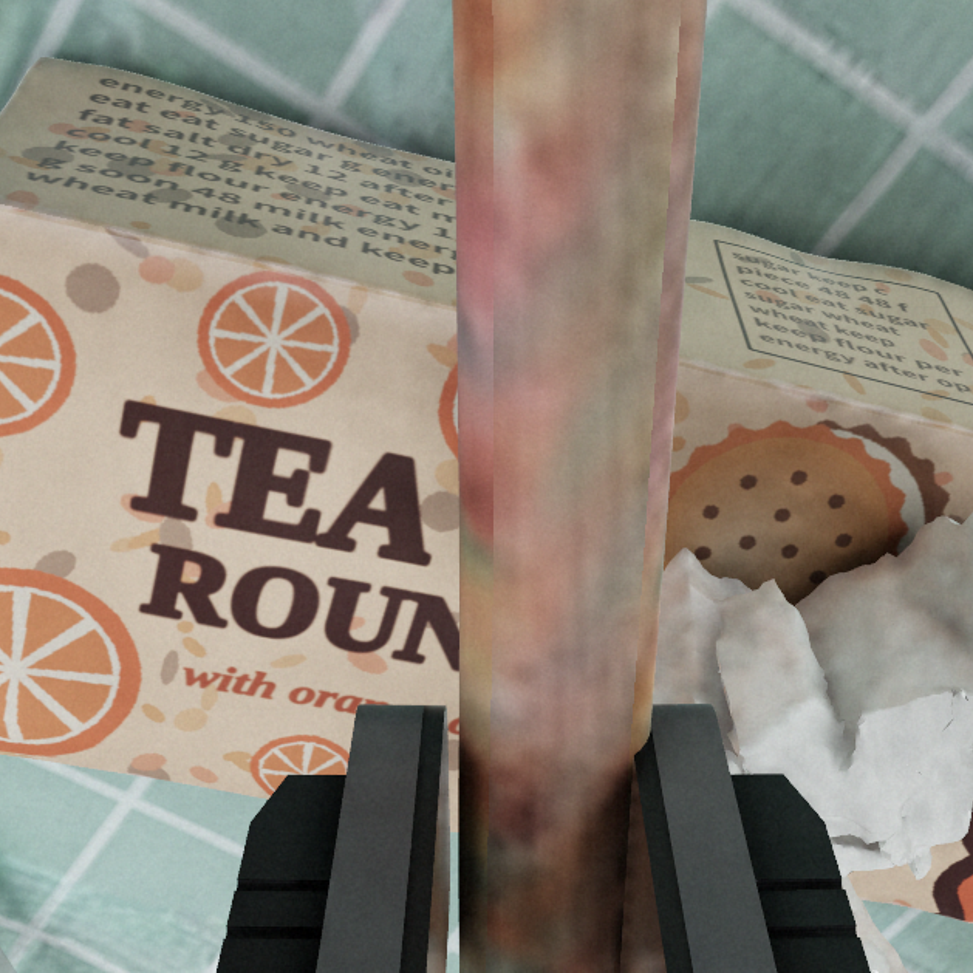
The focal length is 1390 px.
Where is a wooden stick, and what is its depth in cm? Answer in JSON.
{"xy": [531, 808], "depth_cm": 9.9}
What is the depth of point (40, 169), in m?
0.17
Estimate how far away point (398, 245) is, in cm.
17.7
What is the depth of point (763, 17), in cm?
20.0
